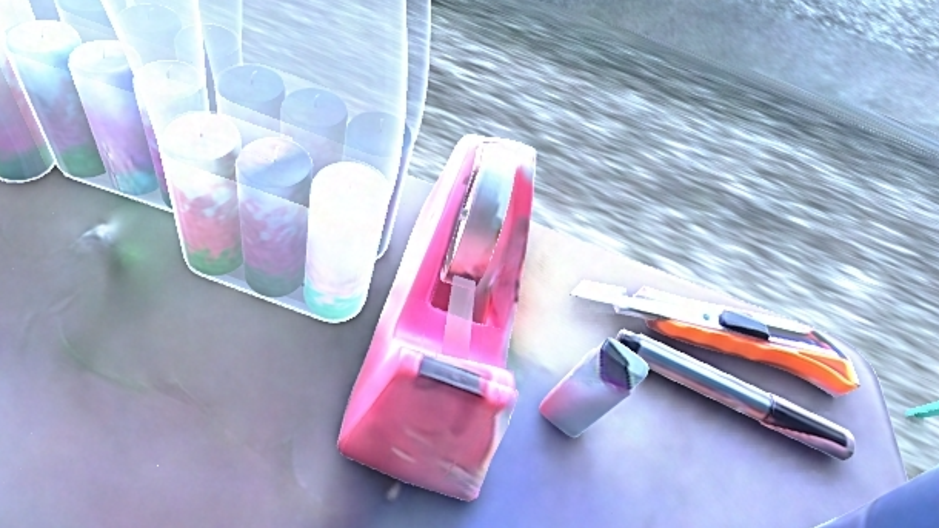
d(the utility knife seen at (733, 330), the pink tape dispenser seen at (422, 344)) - 233 millimeters
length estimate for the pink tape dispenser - 184 millimeters
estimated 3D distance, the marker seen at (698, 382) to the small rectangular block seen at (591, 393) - 105 millimeters
